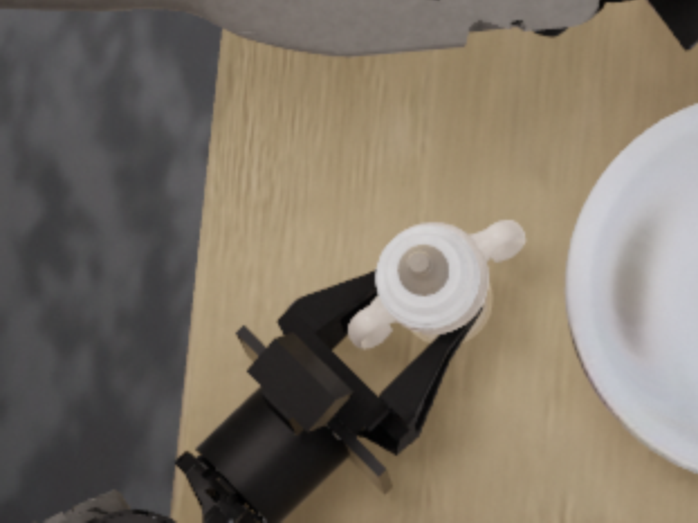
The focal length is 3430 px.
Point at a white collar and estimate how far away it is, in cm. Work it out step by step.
Location: (391, 292)
Edge pixels: (390, 240), (464, 313)
Span in the image = sqrt((464 - 390)^2 + (313 - 240)^2) = 104 px
Actual span ≈ 5.1 cm
Distance from the camera = focal length * actual span / span in the image = 3430 * 5.1 / 104 = 168.2 cm
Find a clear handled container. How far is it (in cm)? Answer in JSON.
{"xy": [371, 335], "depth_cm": 174.5}
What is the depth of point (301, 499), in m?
1.714
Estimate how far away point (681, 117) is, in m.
1.744
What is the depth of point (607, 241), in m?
1.745
